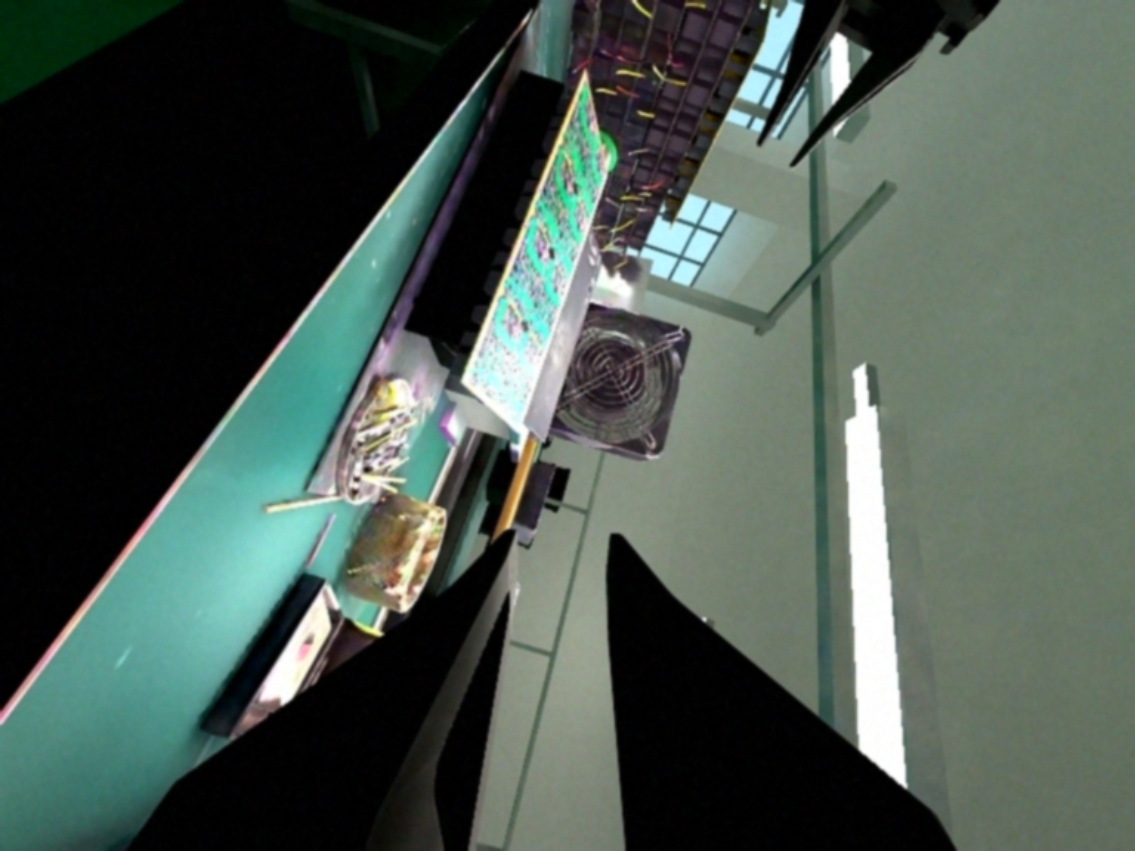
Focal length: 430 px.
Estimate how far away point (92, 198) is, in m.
0.78
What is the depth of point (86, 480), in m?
0.15
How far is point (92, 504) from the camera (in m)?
0.15
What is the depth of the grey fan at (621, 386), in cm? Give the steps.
Real span ≈ 18.8 cm
Opposite edges: (602, 451), (643, 315)
Span in pixels = √((643 − 602)² + (451 − 315)²) = 142 px
Depth = focal length × real span / span in pixels = 430 × 18.8 / 142 = 56.9 cm
